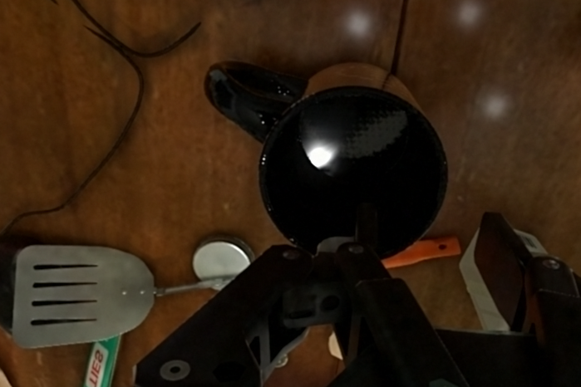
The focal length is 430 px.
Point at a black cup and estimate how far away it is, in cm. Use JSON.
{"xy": [351, 128], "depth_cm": 26.9}
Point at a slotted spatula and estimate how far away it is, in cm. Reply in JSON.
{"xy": [122, 300], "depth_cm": 30.8}
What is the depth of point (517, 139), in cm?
27.5
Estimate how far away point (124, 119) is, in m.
0.28
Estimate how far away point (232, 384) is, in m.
0.08
